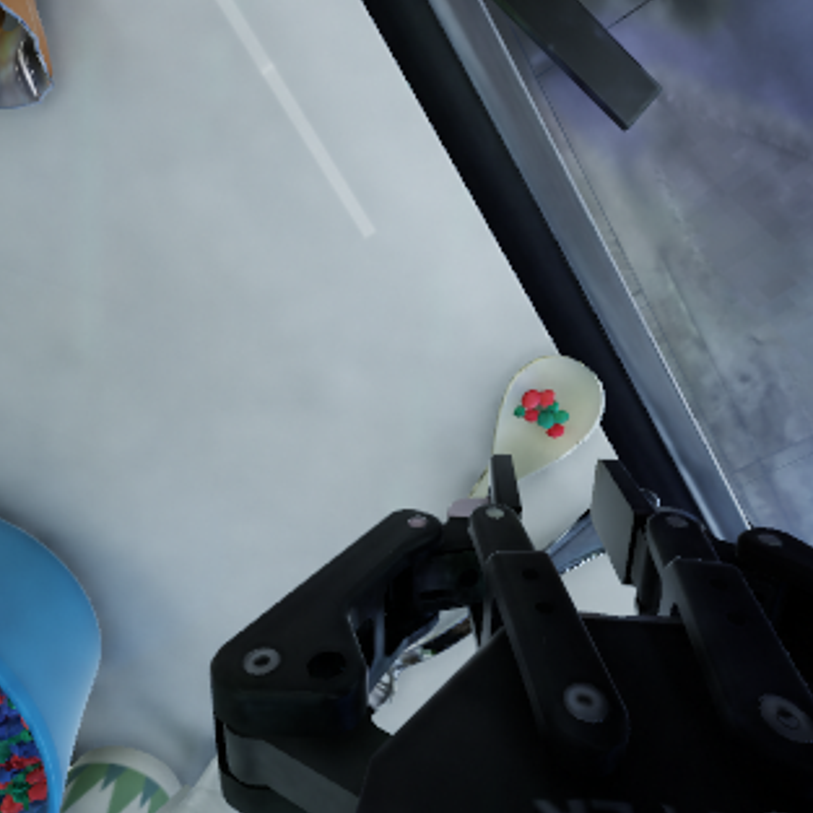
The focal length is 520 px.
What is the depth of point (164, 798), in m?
0.263
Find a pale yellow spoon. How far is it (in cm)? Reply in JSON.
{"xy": [525, 445], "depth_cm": 19.9}
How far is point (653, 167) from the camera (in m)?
0.947
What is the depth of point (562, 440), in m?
0.196
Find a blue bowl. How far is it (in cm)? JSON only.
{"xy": [48, 609], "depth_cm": 20.7}
